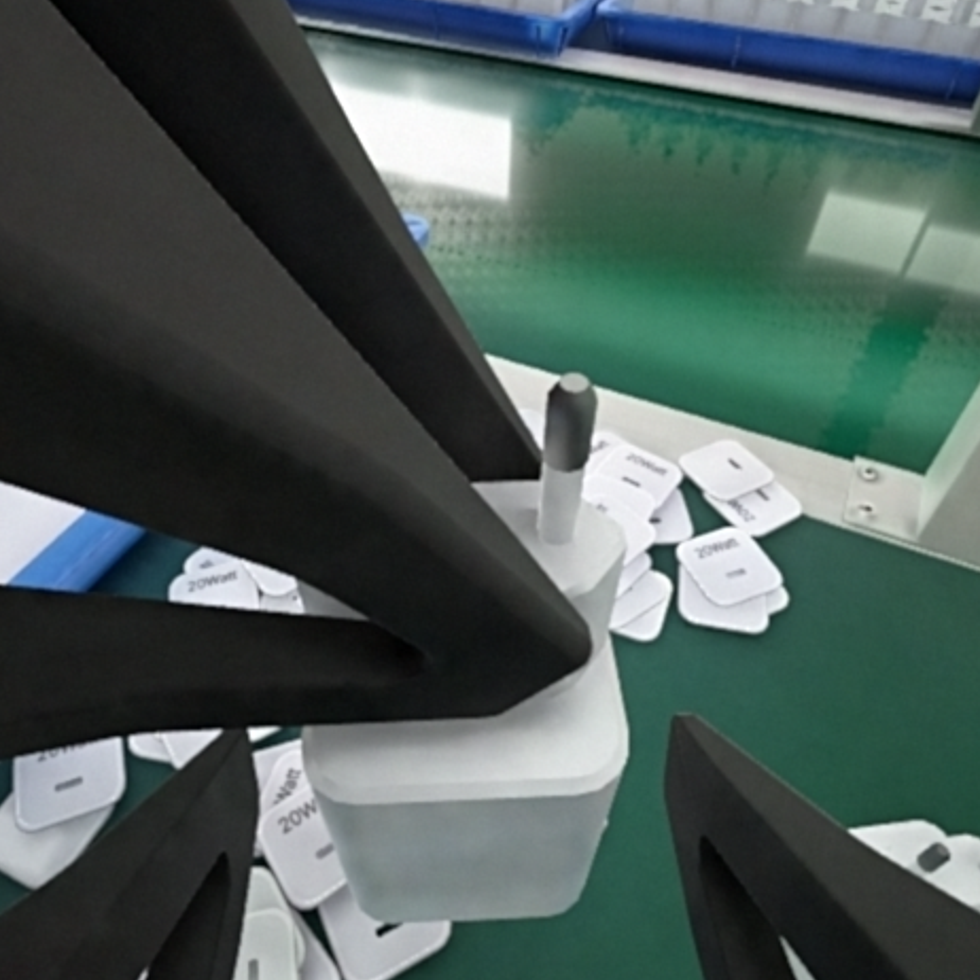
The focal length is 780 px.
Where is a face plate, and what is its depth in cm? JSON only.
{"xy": [724, 556], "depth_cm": 29.8}
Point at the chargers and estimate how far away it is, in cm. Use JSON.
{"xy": [949, 7], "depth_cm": 60.9}
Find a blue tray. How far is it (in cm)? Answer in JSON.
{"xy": [412, 9], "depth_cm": 68.3}
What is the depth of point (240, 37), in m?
0.05
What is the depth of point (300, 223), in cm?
5.7
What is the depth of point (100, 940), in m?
0.06
